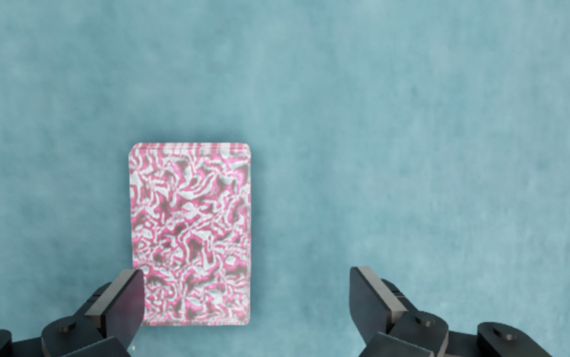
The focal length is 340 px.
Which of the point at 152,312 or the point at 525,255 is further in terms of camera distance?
the point at 525,255

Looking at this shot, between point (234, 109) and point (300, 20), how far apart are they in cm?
5.3

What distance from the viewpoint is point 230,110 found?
165 mm

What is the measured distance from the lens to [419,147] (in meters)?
0.179

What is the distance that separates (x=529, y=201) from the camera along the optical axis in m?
0.190

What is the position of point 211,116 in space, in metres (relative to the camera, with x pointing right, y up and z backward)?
(-0.037, 0.031, -0.165)

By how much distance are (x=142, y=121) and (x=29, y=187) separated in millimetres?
66

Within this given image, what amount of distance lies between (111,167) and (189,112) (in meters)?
0.048

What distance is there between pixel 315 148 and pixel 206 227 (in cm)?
6.7

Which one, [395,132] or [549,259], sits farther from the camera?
[549,259]

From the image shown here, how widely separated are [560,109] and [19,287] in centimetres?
29.1

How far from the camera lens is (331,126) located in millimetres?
172

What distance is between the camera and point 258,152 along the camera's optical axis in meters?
0.170

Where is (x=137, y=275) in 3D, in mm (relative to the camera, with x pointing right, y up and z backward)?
(-58, -37, -129)

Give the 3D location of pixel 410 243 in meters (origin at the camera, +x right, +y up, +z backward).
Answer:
(0.064, -0.033, -0.187)

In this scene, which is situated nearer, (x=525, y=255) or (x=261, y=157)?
(x=261, y=157)

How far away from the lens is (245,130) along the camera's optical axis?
0.168m

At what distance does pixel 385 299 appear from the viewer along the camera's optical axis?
117mm

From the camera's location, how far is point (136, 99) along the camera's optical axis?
15.9cm

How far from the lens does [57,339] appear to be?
8.6 centimetres

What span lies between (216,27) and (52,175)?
109 millimetres
